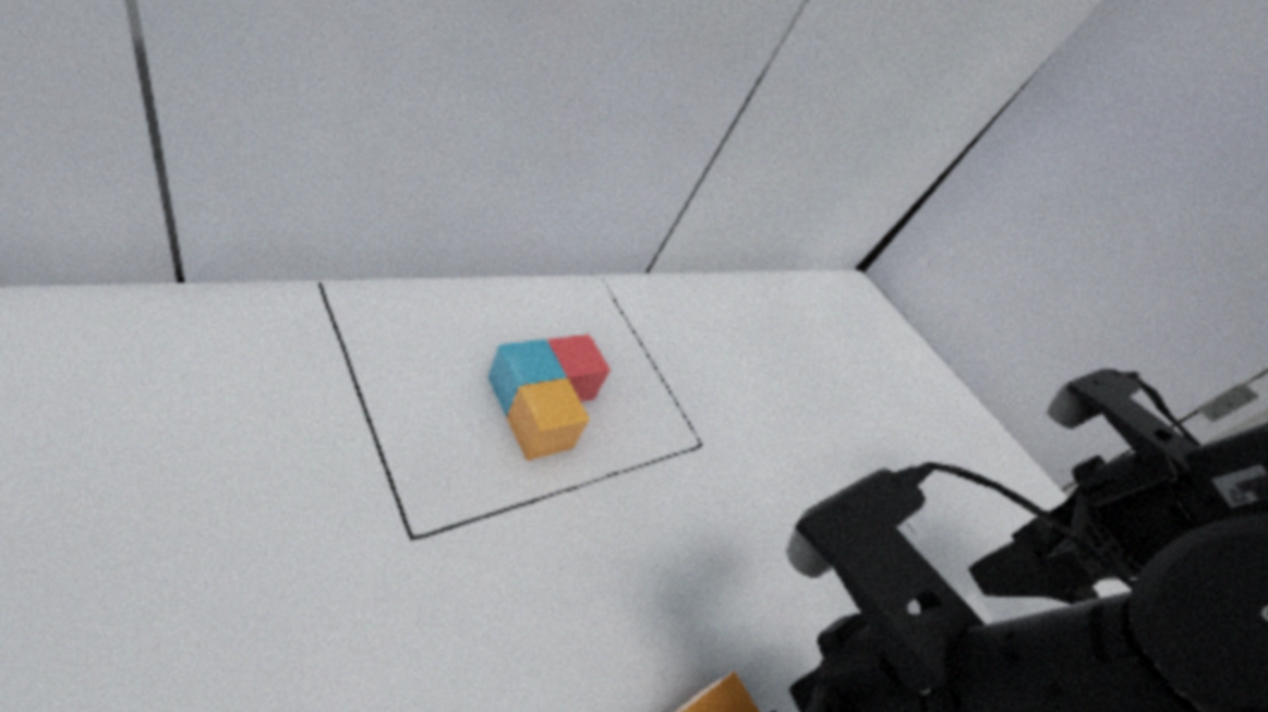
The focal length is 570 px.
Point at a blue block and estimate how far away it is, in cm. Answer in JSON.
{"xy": [521, 363], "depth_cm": 42.3}
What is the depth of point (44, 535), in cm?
27.7
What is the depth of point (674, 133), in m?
0.489
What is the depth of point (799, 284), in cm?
77.7
